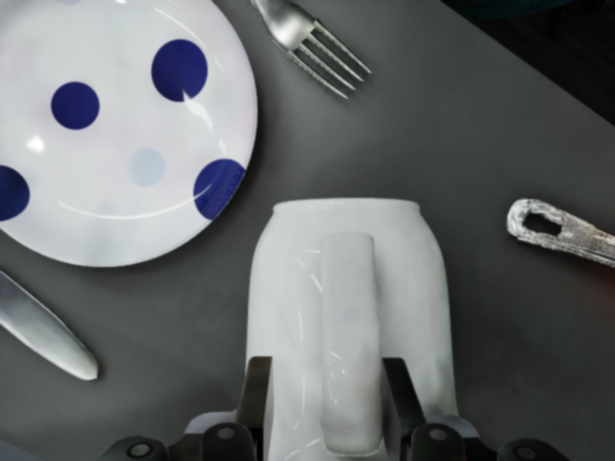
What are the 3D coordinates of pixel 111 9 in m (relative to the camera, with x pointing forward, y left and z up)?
(0.264, 0.090, 0.102)

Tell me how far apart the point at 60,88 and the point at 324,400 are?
0.199 metres

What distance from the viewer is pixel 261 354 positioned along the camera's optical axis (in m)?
0.211

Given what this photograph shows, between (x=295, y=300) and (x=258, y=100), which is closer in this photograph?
(x=295, y=300)

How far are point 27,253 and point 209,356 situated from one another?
0.102 m

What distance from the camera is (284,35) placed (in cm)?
27.1

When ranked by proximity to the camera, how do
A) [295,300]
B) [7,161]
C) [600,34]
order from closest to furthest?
[295,300] < [7,161] < [600,34]

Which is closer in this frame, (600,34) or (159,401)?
(159,401)

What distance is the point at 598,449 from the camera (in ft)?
0.915

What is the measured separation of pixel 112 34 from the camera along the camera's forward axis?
0.267 metres

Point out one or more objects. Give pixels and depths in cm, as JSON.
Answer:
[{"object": "metal knife", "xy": [32, 312], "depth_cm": 27.5}]

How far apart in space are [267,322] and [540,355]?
0.147 metres

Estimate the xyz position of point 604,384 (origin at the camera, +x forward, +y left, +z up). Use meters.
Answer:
(0.278, -0.145, -0.075)

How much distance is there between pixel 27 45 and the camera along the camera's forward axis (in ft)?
0.867

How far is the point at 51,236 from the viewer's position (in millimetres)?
261

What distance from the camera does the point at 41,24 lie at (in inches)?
10.36

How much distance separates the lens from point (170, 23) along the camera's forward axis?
10.38 inches

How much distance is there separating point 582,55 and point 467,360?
105.0cm
